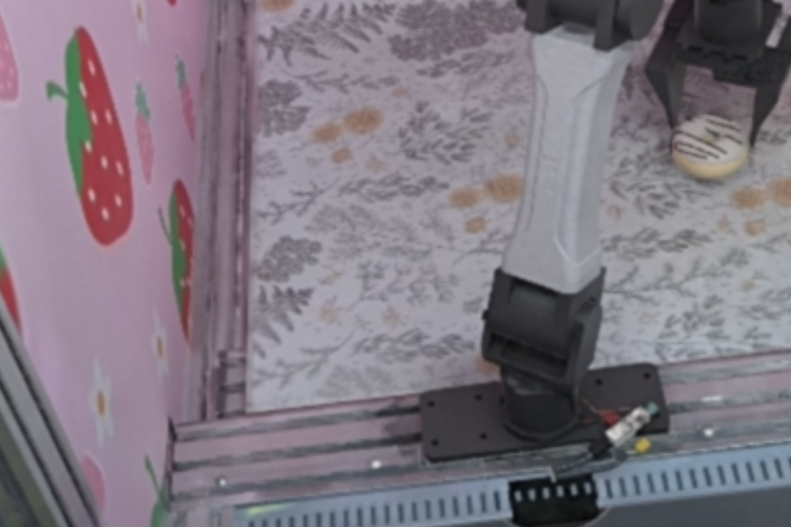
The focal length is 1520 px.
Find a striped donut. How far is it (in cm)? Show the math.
Location: (701, 138)
Edges: (670, 145), (747, 145)
Size in pixels = 747 − 670 = 77 px
Real size ≈ 7.0 cm
Depth = focal length × real size / size in pixels = 1520 × 7.0 / 77 = 138.2 cm
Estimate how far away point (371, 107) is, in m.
1.573
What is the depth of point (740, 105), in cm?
149.0
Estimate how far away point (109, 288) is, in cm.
116.6
